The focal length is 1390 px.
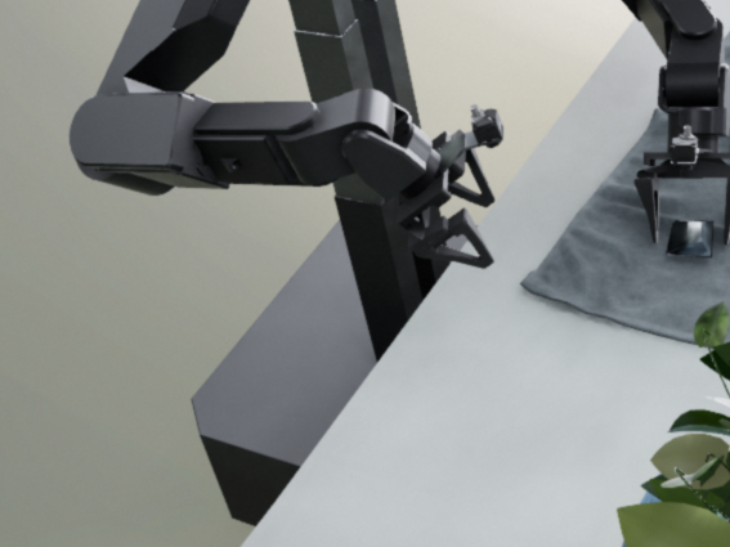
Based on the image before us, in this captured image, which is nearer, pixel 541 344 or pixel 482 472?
pixel 482 472

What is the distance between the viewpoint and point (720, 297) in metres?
1.51

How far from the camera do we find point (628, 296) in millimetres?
1536

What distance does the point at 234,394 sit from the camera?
226.9 cm

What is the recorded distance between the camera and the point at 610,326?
1.51 meters

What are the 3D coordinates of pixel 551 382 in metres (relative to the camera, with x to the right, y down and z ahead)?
(0.197, 0.115, 1.464)

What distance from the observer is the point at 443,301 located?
5.228 feet

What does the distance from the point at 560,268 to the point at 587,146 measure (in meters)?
0.24

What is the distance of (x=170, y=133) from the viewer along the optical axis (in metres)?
1.43

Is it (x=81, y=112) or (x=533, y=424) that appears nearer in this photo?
(x=533, y=424)

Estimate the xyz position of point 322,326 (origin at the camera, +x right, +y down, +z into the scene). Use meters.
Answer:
(-0.072, 0.089, 2.355)

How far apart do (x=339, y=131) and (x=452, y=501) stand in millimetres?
378

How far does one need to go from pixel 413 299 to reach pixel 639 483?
0.84 meters

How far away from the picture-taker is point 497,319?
5.096 feet

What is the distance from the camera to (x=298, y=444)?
2.16 m

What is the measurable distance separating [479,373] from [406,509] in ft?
0.63

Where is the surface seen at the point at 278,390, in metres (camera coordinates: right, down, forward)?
(-0.140, 0.190, 2.256)

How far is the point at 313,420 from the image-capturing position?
219.0cm

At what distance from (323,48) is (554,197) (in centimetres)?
38.3

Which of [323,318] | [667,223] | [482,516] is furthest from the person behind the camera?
[323,318]

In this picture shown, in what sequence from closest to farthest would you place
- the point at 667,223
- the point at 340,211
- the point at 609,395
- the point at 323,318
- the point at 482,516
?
1. the point at 482,516
2. the point at 609,395
3. the point at 667,223
4. the point at 340,211
5. the point at 323,318

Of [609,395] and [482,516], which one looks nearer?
[482,516]

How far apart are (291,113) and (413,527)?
1.384 ft
